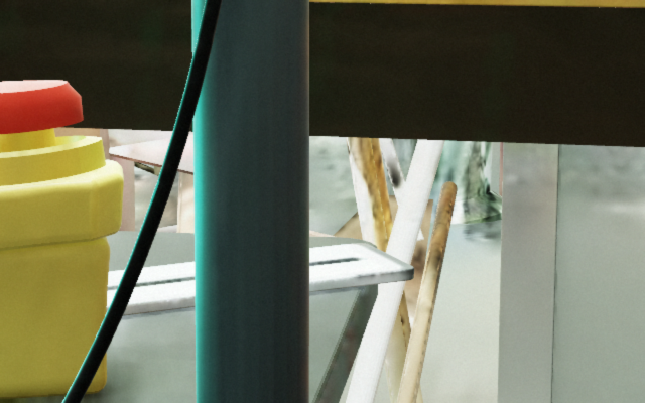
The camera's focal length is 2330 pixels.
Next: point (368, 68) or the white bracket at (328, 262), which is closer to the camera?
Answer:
the white bracket at (328, 262)
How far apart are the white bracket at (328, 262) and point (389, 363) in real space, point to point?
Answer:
1859 millimetres
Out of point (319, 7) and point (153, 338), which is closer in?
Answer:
point (153, 338)
